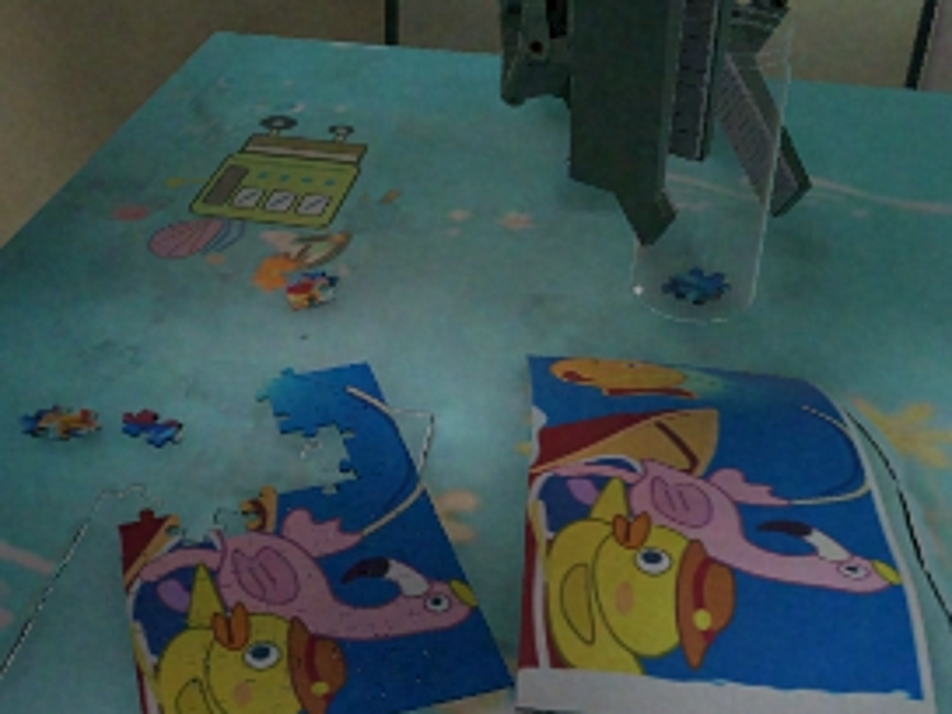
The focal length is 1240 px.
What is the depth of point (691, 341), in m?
0.475
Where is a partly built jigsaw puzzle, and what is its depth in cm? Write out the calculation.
Position in the image: (306, 582)
Edge pixels: (126, 591), (440, 518)
Apparent size = sqrt((440 - 126)^2 + (591 - 518)^2) = 322 px
True size: about 10.1 cm
Distance = focal length * true size / apparent size = 1240 * 10.1 / 322 = 38.9 cm
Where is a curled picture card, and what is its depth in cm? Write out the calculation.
Position in the image: (635, 516)
Edge pixels: (525, 533), (902, 555)
Apparent size = sqrt((902 - 525)^2 + (555 - 533)^2) = 378 px
True size: about 10.9 cm
Distance = focal length * true size / apparent size = 1240 * 10.9 / 378 = 35.8 cm
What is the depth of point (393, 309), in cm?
50.2
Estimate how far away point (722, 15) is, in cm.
29.4
